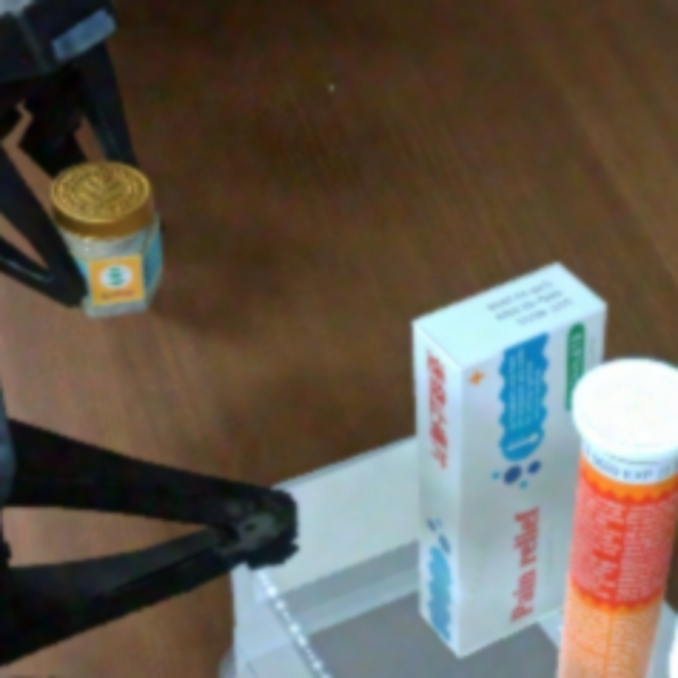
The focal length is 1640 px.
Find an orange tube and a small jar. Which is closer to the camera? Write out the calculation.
Orange tube: pixel (611, 579), depth ~ 44.2 cm
Small jar: pixel (121, 283), depth ~ 66.5 cm
Comparison: 44.2 < 66.5
Closer: orange tube
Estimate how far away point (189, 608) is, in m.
0.664
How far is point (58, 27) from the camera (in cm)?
58.1
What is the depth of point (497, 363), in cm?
45.1
